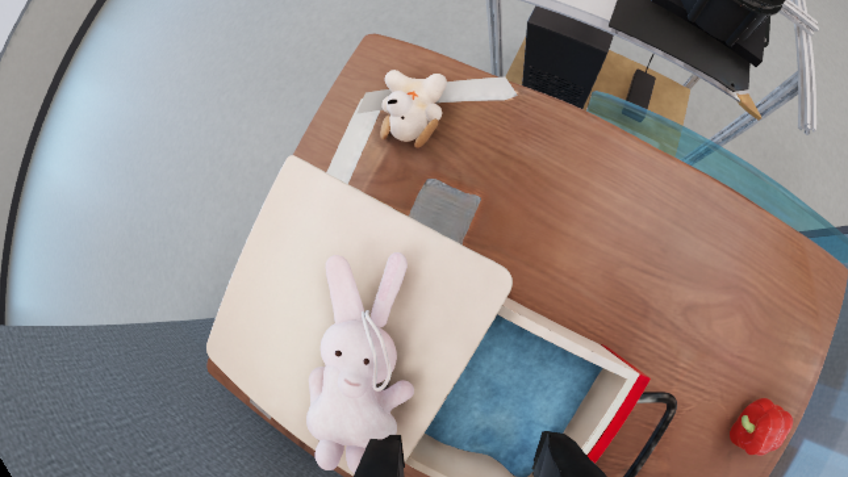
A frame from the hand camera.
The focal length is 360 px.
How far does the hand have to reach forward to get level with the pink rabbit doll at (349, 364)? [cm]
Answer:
3.5
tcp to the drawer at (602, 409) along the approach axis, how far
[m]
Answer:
0.055
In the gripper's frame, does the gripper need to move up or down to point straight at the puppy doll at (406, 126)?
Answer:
up
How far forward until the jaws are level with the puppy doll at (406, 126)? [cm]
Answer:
17.8
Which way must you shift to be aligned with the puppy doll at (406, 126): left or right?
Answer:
left
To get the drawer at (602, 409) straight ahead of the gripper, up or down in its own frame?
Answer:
down
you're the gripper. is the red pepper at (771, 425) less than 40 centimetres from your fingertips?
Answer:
yes
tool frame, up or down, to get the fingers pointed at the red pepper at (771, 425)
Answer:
down
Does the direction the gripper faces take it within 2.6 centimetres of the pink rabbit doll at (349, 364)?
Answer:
no
